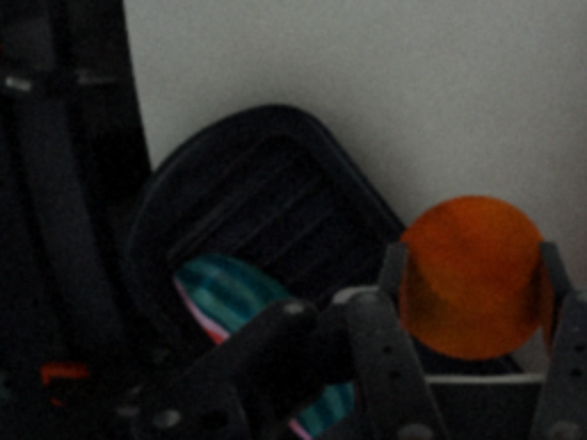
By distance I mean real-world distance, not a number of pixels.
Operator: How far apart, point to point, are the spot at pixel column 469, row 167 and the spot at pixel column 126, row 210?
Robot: About 1.114m
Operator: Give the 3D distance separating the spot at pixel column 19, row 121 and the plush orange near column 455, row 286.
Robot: About 0.291m
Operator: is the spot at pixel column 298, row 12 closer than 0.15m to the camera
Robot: No
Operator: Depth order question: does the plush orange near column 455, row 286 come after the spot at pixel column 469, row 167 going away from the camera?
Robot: No
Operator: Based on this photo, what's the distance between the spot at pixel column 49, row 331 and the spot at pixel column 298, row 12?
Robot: About 0.250m
